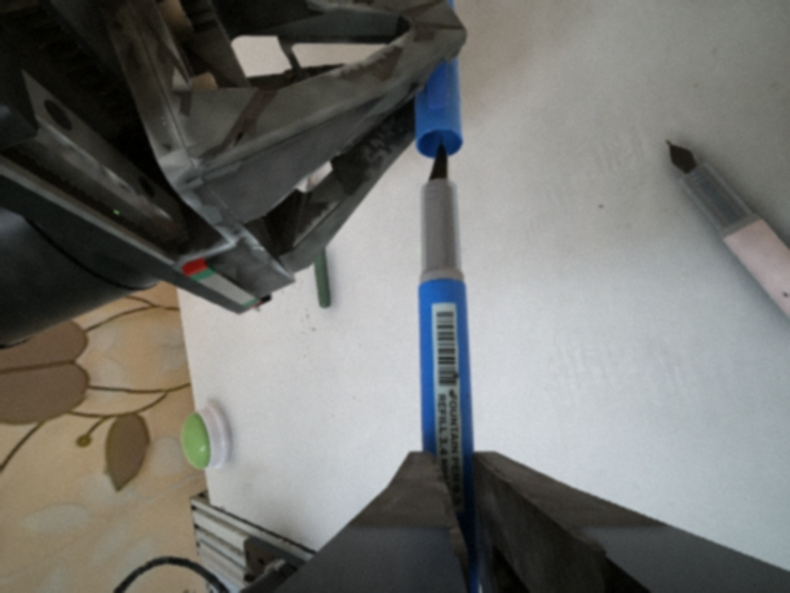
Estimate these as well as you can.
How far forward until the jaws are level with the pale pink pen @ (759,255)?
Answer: Estimated 5.4 centimeters.
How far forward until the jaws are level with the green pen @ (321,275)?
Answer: Estimated 22.9 centimeters.
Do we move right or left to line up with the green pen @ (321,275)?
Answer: Left!
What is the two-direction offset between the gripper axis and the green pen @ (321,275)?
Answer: Shift 7.6 centimeters to the left and 2.6 centimeters up.
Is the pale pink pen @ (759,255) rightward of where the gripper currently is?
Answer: yes
